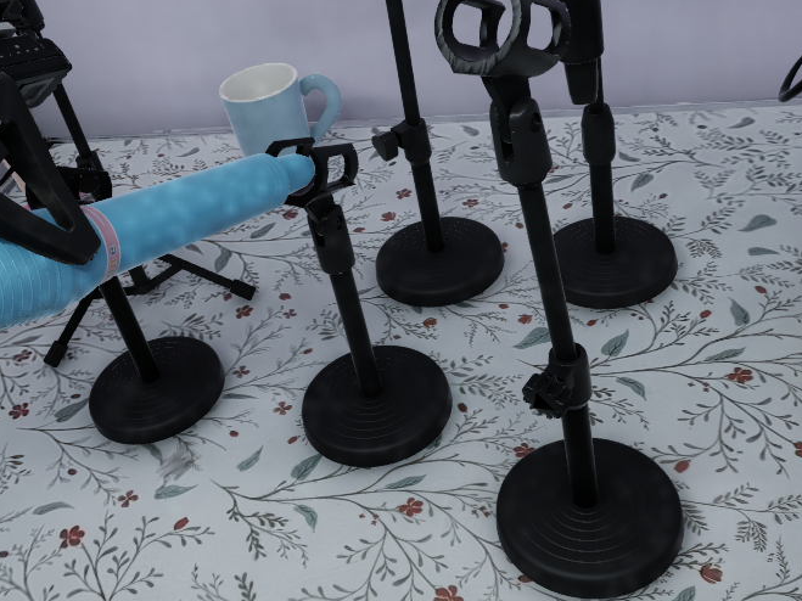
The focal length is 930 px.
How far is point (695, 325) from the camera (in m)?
0.709
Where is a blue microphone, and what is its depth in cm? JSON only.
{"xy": [207, 206], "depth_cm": 45.8}
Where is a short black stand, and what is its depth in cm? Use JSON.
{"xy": [121, 400], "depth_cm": 74.8}
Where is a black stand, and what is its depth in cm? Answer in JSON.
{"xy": [605, 246], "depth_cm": 76.2}
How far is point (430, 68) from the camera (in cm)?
103.9
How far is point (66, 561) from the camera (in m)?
0.653
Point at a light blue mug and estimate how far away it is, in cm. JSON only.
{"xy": [253, 91], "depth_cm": 100.5}
